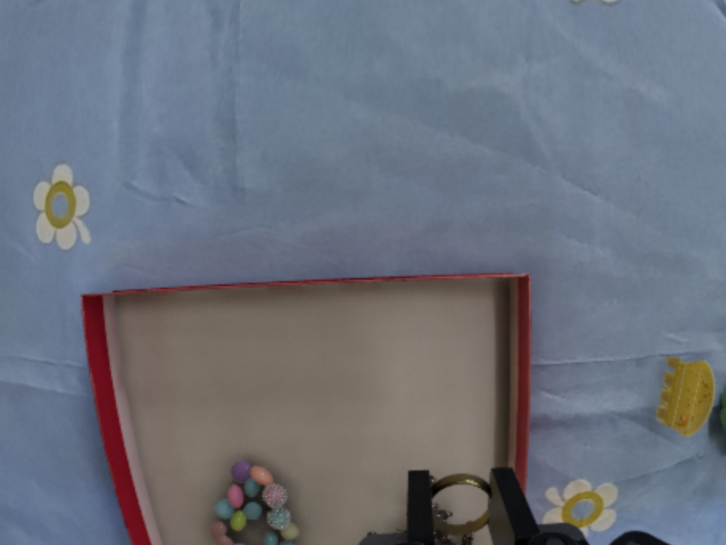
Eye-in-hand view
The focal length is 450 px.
Q: distance from camera to the colourful beaded bracelet at (278, 521) (centimeters)? Answer in JSON.
A: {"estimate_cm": 20.3}
Q: distance from camera to the spot at (663, 37) (centimeters)? Answer in JSON.
A: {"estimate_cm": 17.9}
Q: distance from camera to the spot at (394, 158) (centimeters)? Answer in JSON.
A: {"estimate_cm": 20.0}
Q: distance from camera to the spot at (625, 77) (centimeters)? Answer in JSON.
A: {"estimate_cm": 18.4}
Q: distance from camera to the spot at (482, 64) (centimeters)? Answer in JSON.
A: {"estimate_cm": 19.0}
